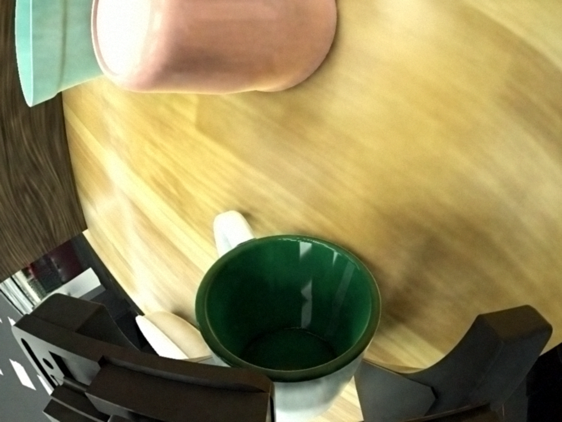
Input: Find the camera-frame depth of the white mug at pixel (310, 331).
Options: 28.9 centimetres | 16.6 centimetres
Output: 16.6 centimetres
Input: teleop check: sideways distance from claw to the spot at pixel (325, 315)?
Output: right: 1.9 centimetres
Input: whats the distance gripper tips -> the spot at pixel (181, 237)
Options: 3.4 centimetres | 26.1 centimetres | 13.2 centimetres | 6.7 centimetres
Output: 13.2 centimetres
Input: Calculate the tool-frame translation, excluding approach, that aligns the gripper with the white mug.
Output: right: 1.2 centimetres / up: 0.2 centimetres
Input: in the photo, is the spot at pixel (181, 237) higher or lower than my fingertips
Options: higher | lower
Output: higher
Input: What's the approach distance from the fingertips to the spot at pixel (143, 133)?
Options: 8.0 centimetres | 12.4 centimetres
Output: 8.0 centimetres
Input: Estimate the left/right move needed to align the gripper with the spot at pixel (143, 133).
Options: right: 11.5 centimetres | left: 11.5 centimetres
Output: left: 11.5 centimetres
